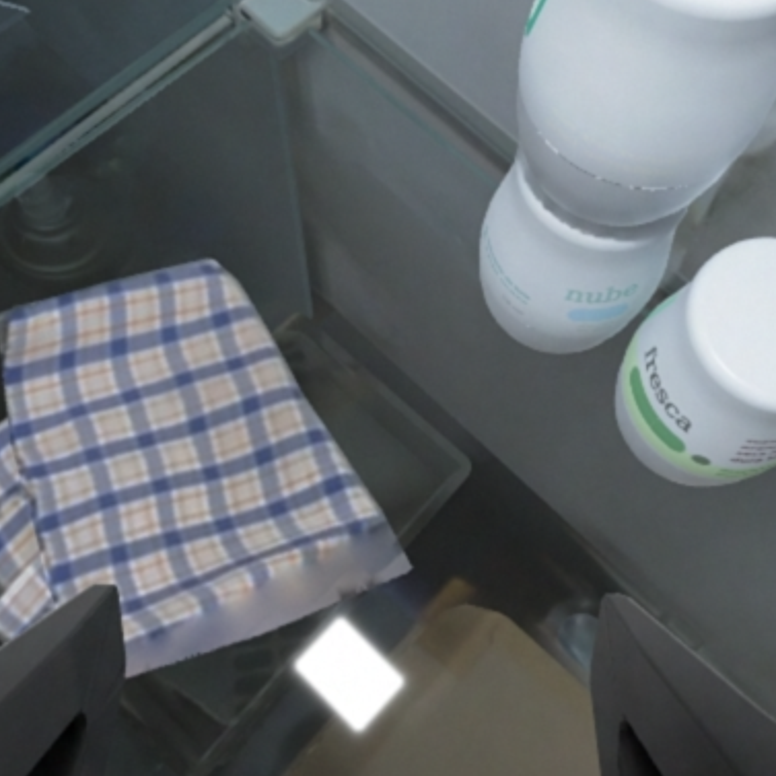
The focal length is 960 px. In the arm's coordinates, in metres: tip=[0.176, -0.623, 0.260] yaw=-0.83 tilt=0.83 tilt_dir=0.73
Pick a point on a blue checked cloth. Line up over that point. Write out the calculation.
Blue checked cloth: at (225, 538)
Where the gripper would land: (365, 684)
Offset right in the image ≈ -0.041 m
Offset up in the image ≈ 0.039 m
Image right, in the arm's axes = (cos(yaw), sin(yaw)) = (cos(-0.83), sin(-0.83)) = (0.675, -0.738)
Image up, in the arm's axes = (-sin(yaw), cos(yaw)) = (0.738, 0.675)
Move = offset right × image right + offset up × image up = -0.041 × (0.675, -0.738) + 0.039 × (0.738, 0.675) = (0.001, 0.057) m
Target = tip + move = (0.176, -0.623) + (0.001, 0.057) = (0.177, -0.566) m
Length of the move = √(0.001² + 0.057²) = 0.057 m
Already lined up (within 0.02 m)? 0.057 ≥ 0.02, so no
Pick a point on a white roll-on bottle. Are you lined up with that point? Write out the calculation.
White roll-on bottle: at (715, 383)
Where the gripper would land: (365, 684)
Offset right in the image ≈ 0.081 m
Offset up in the image ≈ 0.064 m
Image right, in the arm's axes = (cos(yaw), sin(yaw)) = (cos(-0.83), sin(-0.83)) = (0.675, -0.738)
Image up, in the arm's axes = (-sin(yaw), cos(yaw)) = (0.738, 0.675)
Move = offset right × image right + offset up × image up = 0.081 × (0.675, -0.738) + 0.064 × (0.738, 0.675) = (0.102, -0.017) m
Target = tip + move = (0.176, -0.623) + (0.102, -0.017) = (0.278, -0.640) m
Length of the move = √(0.102² + (-0.017)²) = 0.103 m
Lined up (within 0.02 m)? 0.103 ≥ 0.02, so no
